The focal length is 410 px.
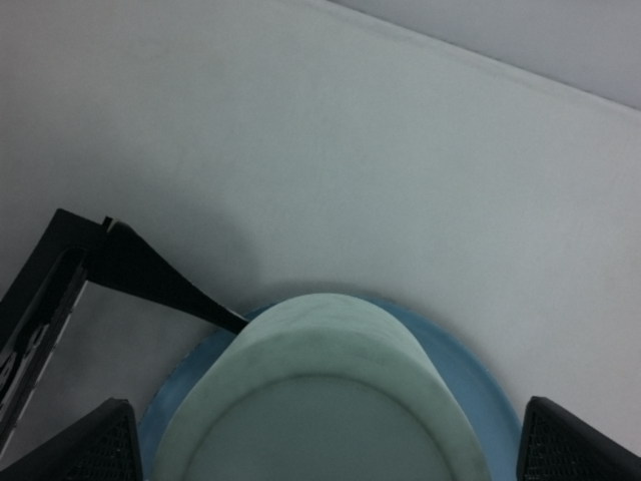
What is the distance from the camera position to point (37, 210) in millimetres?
207

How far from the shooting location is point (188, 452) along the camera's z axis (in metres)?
0.064

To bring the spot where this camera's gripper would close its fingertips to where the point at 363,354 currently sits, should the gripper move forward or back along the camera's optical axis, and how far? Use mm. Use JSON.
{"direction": "back", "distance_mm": 19}

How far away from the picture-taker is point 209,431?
0.214 feet

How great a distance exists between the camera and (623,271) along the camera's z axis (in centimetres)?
21.2

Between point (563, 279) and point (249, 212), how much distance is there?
0.163 m

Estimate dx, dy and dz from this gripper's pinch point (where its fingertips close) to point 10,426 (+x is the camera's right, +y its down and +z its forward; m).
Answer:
(-0.115, 0.028, 0.065)

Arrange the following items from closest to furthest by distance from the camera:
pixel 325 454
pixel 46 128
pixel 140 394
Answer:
pixel 325 454 → pixel 140 394 → pixel 46 128

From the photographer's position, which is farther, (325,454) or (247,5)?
(247,5)

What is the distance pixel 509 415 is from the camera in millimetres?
190

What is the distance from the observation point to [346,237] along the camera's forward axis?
0.210 m

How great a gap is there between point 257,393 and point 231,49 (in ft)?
0.684

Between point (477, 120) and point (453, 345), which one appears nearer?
point (453, 345)

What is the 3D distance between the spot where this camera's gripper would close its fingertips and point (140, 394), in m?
0.142

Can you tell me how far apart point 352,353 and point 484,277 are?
0.162 meters

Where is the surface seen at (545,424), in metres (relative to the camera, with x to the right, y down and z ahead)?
(0.042, 0.034, 0.077)

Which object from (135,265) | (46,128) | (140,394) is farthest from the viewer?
(46,128)

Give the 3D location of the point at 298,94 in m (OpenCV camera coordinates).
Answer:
(-0.012, -0.078, 0.223)

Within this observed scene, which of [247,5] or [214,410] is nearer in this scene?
[214,410]

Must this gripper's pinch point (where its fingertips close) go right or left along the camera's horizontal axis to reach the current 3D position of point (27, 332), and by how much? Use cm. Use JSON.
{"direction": "left", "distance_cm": 10.6}

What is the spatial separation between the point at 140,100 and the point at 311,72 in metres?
0.092

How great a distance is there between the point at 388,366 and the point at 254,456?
0.082ft

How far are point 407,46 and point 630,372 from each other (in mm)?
203

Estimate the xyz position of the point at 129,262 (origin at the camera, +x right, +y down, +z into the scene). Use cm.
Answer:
(-6.8, 0.8, 14.8)

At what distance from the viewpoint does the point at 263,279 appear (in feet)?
0.673

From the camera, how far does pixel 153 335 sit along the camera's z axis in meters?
0.199

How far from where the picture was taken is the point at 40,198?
20.8cm
